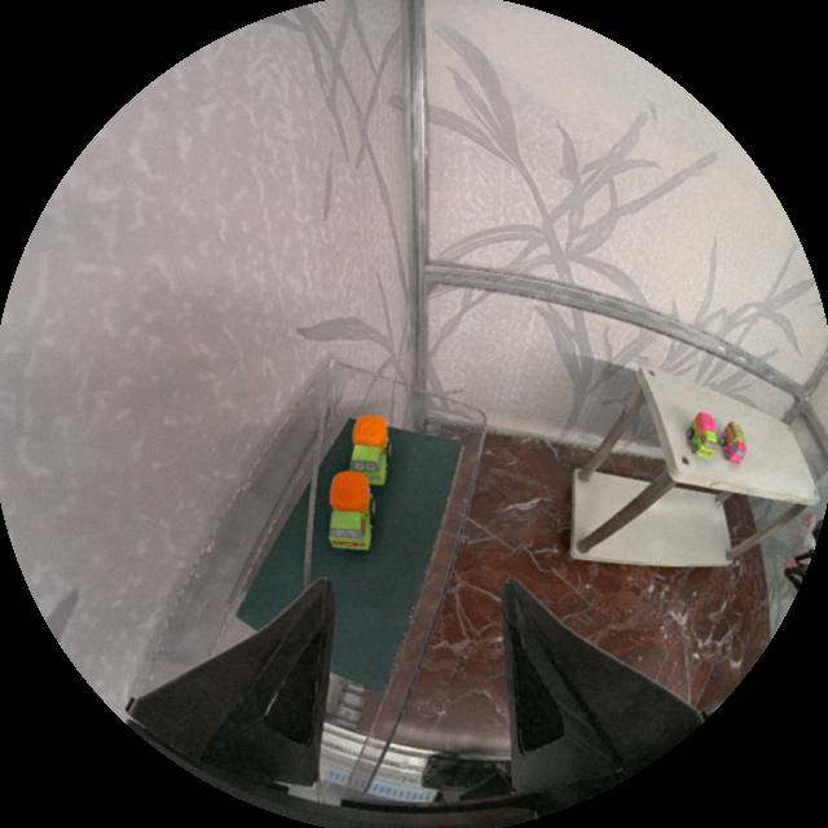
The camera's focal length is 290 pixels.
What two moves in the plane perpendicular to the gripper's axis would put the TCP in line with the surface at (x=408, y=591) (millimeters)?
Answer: left: 7, down: 77
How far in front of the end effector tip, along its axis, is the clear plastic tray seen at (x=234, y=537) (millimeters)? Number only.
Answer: 61
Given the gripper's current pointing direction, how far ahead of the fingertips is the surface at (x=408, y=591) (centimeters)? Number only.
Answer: 6.2
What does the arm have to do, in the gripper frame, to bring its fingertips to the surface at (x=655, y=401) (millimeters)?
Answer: right: 307, up: 16, forward: 223
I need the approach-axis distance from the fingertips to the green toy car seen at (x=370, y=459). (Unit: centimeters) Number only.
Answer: 12.6
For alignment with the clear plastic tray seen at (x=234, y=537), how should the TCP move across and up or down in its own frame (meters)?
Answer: left: 0.126, down: 0.042
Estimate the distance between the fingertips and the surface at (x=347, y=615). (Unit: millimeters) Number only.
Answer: 108
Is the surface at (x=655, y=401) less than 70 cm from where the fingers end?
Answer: yes
